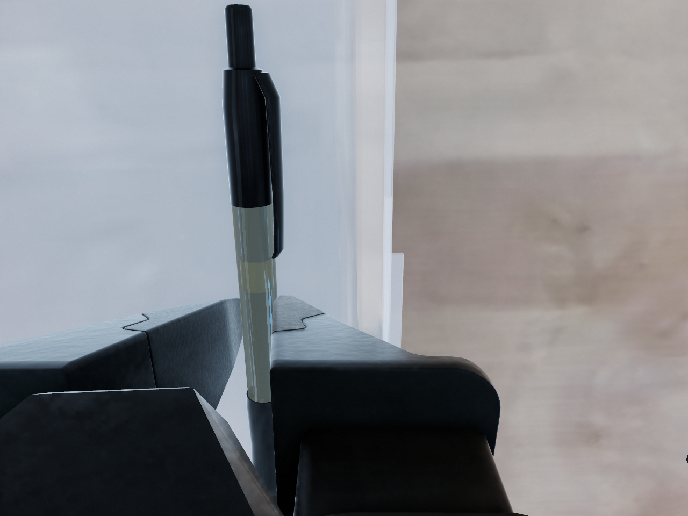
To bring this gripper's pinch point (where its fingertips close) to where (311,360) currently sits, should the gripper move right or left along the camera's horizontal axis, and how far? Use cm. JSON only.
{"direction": "right", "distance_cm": 1.8}

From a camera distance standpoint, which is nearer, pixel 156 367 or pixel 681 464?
pixel 156 367

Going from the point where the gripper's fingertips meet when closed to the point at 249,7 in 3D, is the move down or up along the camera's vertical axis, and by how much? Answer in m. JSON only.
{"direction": "up", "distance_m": 0.065}

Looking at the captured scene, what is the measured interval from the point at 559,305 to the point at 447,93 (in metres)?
0.074

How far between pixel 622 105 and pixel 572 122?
1.3 cm

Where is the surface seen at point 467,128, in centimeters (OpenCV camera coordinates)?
(3.3, -3.5, 13.6)

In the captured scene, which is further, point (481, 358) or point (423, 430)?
point (481, 358)

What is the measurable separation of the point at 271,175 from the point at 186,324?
3.8 cm

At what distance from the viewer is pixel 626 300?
157mm

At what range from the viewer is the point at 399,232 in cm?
14.7

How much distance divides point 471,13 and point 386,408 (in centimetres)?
10.4

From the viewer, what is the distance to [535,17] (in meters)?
0.125

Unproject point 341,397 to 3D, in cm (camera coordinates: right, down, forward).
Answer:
(0.0, 1.7, 6.3)

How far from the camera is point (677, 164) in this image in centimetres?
14.0

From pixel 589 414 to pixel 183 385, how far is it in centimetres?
14.2

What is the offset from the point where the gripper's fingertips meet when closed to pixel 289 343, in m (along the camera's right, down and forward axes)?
(0.014, -0.001, -0.063)

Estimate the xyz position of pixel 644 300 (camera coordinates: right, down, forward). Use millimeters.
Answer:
(93, 13, 157)

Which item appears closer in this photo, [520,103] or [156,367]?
[156,367]

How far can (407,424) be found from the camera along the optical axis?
6.4 cm

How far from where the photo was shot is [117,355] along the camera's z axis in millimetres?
73

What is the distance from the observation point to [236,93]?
4.19 inches

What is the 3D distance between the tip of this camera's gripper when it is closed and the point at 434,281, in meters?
0.053

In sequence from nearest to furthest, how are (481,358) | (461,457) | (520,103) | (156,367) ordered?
(461,457) → (156,367) → (520,103) → (481,358)

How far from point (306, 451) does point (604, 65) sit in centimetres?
12.4

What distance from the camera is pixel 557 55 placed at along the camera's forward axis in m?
0.129

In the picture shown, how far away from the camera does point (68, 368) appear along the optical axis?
6.2cm

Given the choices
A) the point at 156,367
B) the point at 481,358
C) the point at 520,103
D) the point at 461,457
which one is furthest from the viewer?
the point at 481,358
